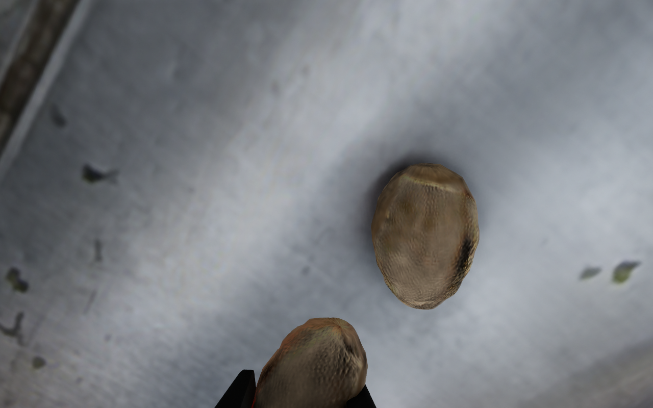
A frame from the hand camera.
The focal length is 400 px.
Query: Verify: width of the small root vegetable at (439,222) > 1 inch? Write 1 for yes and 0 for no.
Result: 1
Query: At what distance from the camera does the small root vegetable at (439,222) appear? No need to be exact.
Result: 13 centimetres
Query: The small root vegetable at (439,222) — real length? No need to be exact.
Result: 5 centimetres
